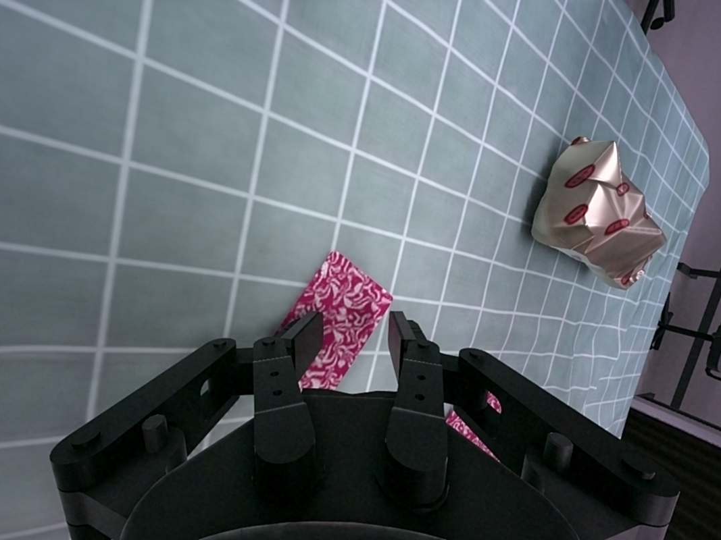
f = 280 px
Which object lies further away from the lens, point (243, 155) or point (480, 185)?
point (480, 185)
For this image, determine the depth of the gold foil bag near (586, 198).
Maybe 21 cm.
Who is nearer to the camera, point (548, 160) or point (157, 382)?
Looks like point (157, 382).
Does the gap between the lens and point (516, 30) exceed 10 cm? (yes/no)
Yes.
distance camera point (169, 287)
It's about 12 cm away.
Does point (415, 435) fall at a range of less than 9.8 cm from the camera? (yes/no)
Yes.
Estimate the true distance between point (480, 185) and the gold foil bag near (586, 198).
Looks like 8 cm.
